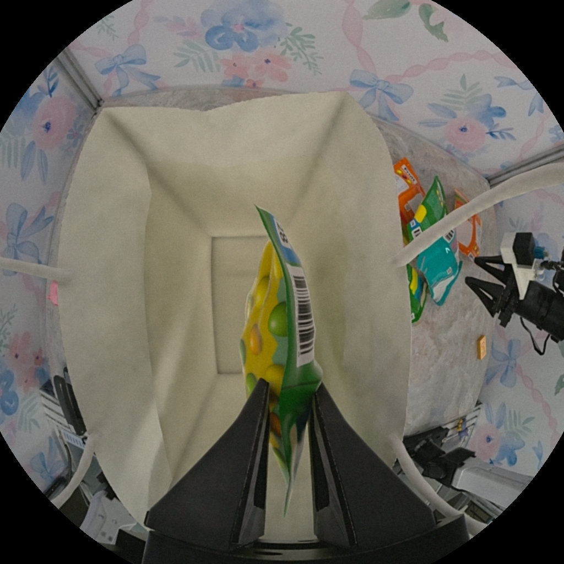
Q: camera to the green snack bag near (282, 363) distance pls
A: 8.1 cm
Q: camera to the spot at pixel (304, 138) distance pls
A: 9.4 cm
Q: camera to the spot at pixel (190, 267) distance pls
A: 19.8 cm
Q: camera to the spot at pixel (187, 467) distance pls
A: 11.0 cm
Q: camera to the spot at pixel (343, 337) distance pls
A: 11.6 cm
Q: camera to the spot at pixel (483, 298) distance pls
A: 24.6 cm
